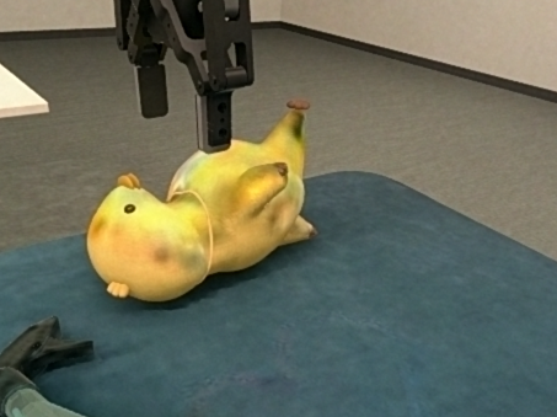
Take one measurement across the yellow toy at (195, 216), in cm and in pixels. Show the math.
Real span: about 19.1 cm
Opposite edges: (92, 263), (302, 169)
Span in pixels = sqrt((302 - 92)^2 + (263 - 169)^2) = 230 px
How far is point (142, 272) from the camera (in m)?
0.393
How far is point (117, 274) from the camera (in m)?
0.398
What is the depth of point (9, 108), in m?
1.095
